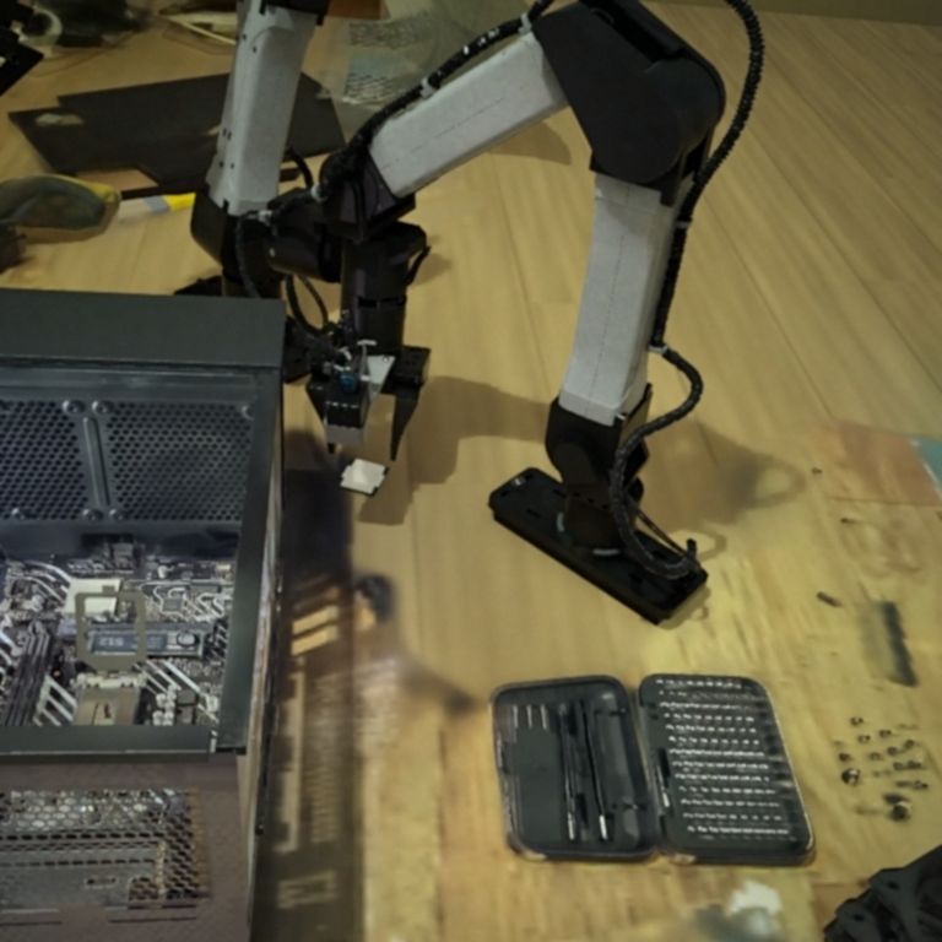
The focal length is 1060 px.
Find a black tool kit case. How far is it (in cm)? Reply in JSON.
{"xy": [741, 812], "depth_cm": 74.1}
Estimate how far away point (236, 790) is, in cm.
52.8
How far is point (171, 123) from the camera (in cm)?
155.7
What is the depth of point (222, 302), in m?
0.811
